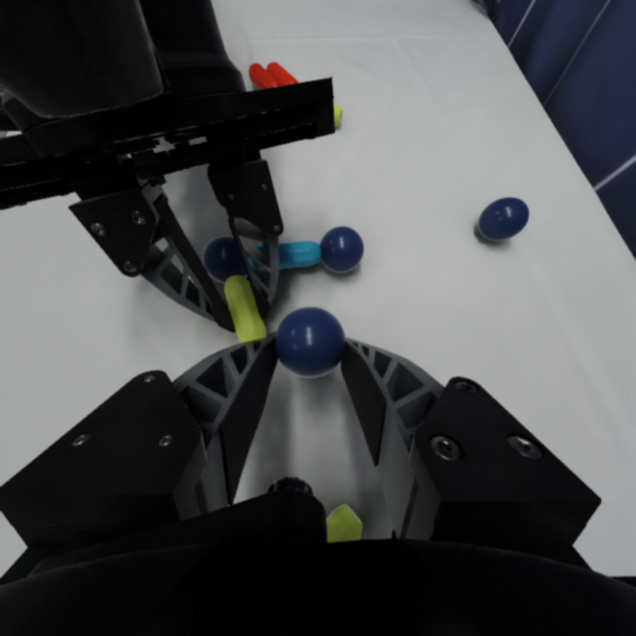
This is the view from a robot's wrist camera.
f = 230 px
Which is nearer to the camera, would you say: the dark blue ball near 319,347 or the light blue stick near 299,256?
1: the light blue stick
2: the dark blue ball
2
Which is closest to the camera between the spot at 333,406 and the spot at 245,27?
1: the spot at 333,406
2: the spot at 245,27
1
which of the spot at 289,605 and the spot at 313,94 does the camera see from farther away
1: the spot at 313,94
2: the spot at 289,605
1
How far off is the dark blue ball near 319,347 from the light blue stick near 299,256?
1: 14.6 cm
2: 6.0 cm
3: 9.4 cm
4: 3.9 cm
3
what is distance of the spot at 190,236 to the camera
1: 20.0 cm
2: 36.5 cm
1
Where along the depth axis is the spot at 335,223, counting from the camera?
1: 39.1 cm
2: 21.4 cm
2
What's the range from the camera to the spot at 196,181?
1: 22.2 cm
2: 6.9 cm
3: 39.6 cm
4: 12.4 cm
1
